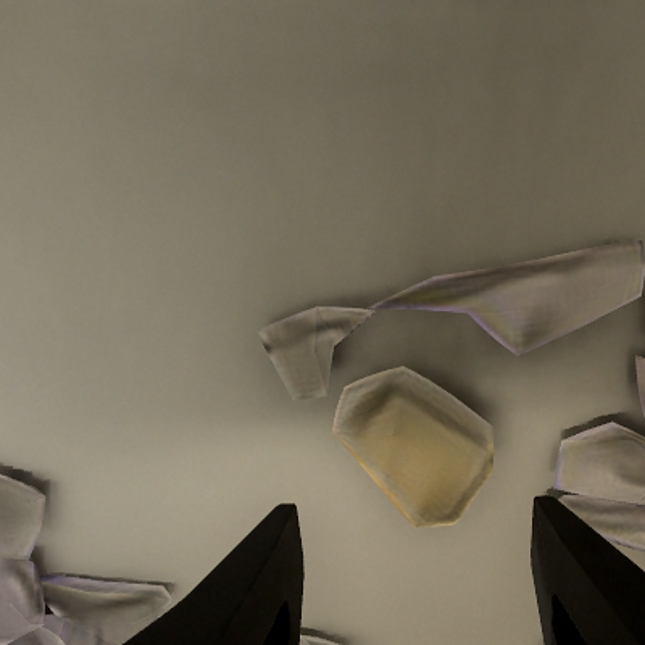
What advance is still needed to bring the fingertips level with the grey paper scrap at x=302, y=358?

0.8 in

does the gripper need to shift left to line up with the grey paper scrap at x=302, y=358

Yes

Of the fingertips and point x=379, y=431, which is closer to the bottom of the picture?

The fingertips

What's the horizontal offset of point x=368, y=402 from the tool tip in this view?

0.3 in left

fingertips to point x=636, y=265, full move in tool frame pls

1.5 in right, then 1.5 in up, then 0.9 in forward

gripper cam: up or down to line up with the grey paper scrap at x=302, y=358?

Up

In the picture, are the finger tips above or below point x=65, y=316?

Below

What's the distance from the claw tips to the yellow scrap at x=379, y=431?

0.9 in

